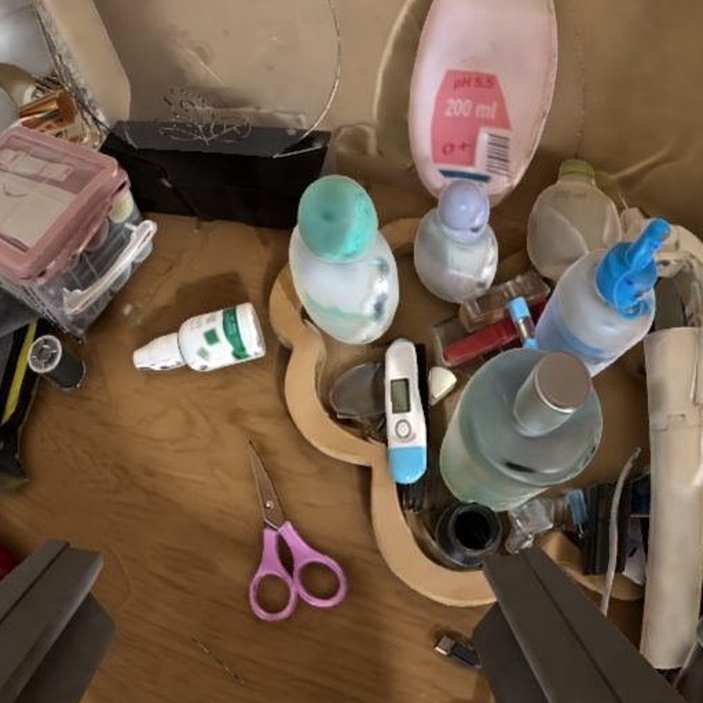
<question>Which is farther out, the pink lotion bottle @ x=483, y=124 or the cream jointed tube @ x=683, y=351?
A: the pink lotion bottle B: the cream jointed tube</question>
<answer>A</answer>
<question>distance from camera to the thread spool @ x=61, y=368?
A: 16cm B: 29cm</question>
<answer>B</answer>
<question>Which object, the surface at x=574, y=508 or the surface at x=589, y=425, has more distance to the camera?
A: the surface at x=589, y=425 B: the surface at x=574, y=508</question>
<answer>B</answer>
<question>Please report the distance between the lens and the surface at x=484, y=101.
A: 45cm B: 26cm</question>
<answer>B</answer>
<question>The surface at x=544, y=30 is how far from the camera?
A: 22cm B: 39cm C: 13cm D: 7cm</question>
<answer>A</answer>
